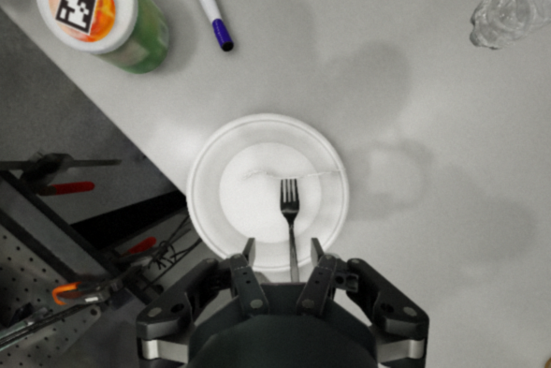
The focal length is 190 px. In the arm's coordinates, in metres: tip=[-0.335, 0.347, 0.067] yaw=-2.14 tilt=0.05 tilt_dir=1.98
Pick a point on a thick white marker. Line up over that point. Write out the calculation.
Thick white marker: pixel (206, 4)
Where the gripper would land: (285, 215)
Error right in the image ≈ -0.100 m
Error up in the image ≈ 0.279 m
Image right, in the arm's axes = (cos(yaw), sin(yaw)) = (cos(-2.14), sin(-2.14)) = (-0.539, -0.842)
Image up, in the arm's axes = (-sin(yaw), cos(yaw)) = (0.842, -0.539)
Move = error right × image right + error up × image up = -0.100 × (-0.539, -0.842) + 0.279 × (0.842, -0.539) = (0.289, -0.066) m
Target = tip + move = (-0.335, 0.347) + (0.289, -0.066) = (-0.046, 0.281) m
Length of the move = √(0.289² + (-0.066)²) = 0.296 m
Lined up to begin with (within 0.02 m)? 0.296 ≥ 0.02, so no
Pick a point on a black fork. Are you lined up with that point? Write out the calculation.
Black fork: pixel (290, 209)
Where the gripper would land: (285, 215)
Error right in the image ≈ 0.008 m
Error up in the image ≈ 0.017 m
Image right, in the arm's axes = (cos(yaw), sin(yaw)) = (cos(-2.14), sin(-2.14)) = (-0.539, -0.842)
Image up, in the arm's axes = (-sin(yaw), cos(yaw)) = (0.842, -0.539)
Move = error right × image right + error up × image up = 0.008 × (-0.539, -0.842) + 0.017 × (0.842, -0.539) = (0.010, -0.016) m
Target = tip + move = (-0.335, 0.347) + (0.010, -0.016) = (-0.325, 0.331) m
Length of the move = √(0.010² + (-0.016)²) = 0.019 m
Lined up (within 0.02 m)? 0.019 < 0.02, so yes
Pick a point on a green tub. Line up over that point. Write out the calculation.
Green tub: pixel (125, 50)
Where the gripper would land: (285, 215)
Error right in the image ≈ -0.182 m
Error up in the image ≈ 0.211 m
Image right, in the arm's axes = (cos(yaw), sin(yaw)) = (cos(-2.14), sin(-2.14)) = (-0.539, -0.842)
Image up, in the arm's axes = (-sin(yaw), cos(yaw)) = (0.842, -0.539)
Move = error right × image right + error up × image up = -0.182 × (-0.539, -0.842) + 0.211 × (0.842, -0.539) = (0.276, 0.040) m
Target = tip + move = (-0.335, 0.347) + (0.276, 0.040) = (-0.059, 0.387) m
Length of the move = √(0.276² + 0.040²) = 0.279 m
Lined up to begin with (within 0.02 m)? 0.279 ≥ 0.02, so no
